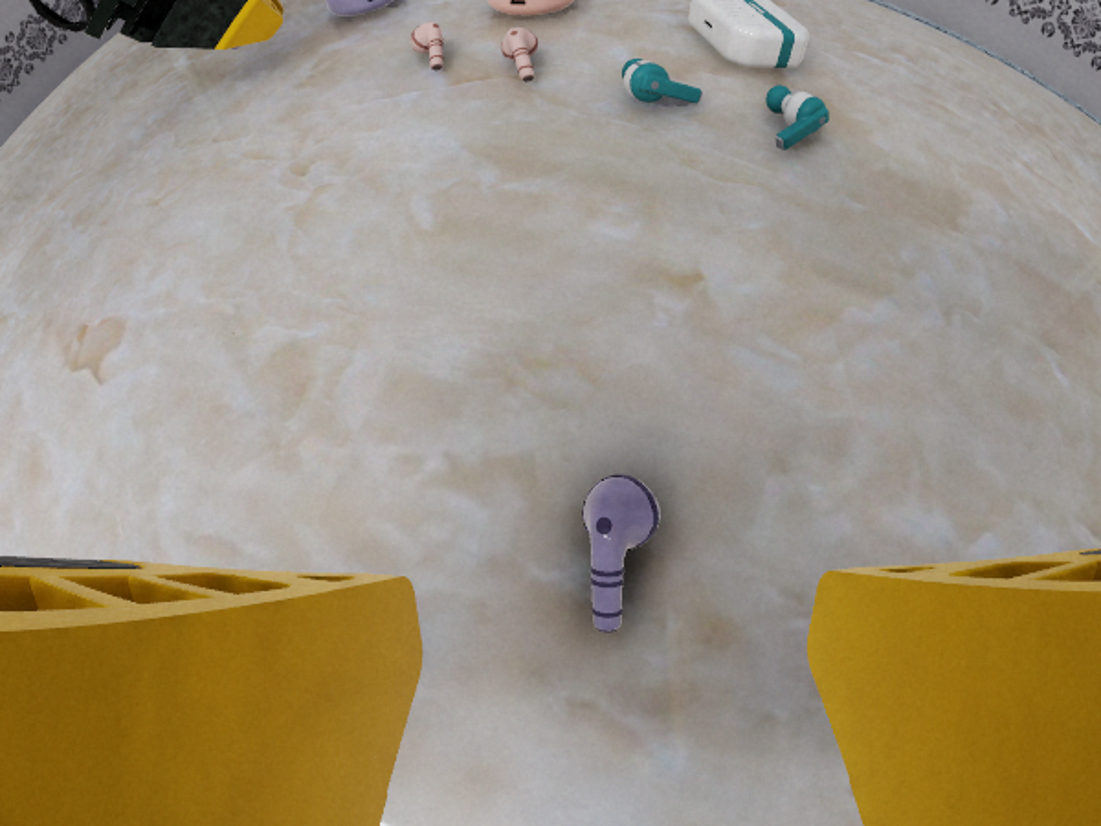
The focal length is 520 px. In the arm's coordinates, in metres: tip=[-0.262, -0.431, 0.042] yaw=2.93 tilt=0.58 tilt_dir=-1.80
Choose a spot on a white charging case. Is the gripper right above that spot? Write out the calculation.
White charging case: pixel (778, 33)
Spot straight below the gripper: (605, 628)
Offset right in the image ≈ 0.084 m
Offset up in the image ≈ 0.231 m
Image right, in the arm's axes = (cos(yaw), sin(yaw)) = (cos(2.93), sin(2.93)) = (-0.978, 0.210)
Image up, in the arm's axes = (-sin(yaw), cos(yaw)) = (-0.210, -0.978)
Move = offset right × image right + offset up × image up = 0.084 × (-0.978, 0.210) + 0.231 × (-0.210, -0.978) = (-0.131, -0.208) m
New position = tip + move = (-0.262, -0.431) + (-0.131, -0.208) = (-0.393, -0.639) m
Distance to move = √((-0.131)² + (-0.208)²) = 0.246 m
Lined up (within 0.02 m)? 0.246 ≥ 0.02, so no
